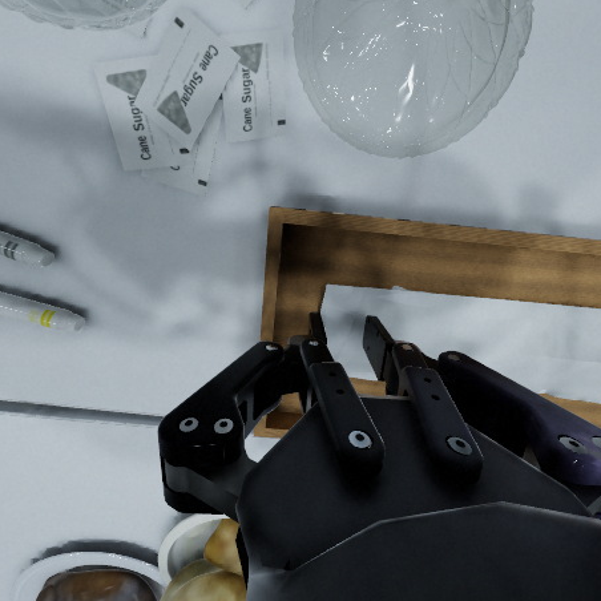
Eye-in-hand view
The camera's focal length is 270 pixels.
What up/down adjustment of the end effector, in its own frame, centers it on the sugar packet at (246, 100) in centimeters?

Up 13.0 centimeters.

Approach-axis distance from fingertips to the sugar packet at (246, 100), please. Answer in centimeters.

Approx. 2.4 centimeters.

Looking down the gripper's axis, how far ahead of the tips is the point at (27, 368) in centimeters?

Approx. 2.6 centimeters.

If the end effector should aim straight at the point at (27, 368), what in-plane move is needed in centimeters?

Left 23.3 centimeters / down 4.8 centimeters.

Which way is the sugar packet at (246, 100), left or right of the gripper jaws?

Left.

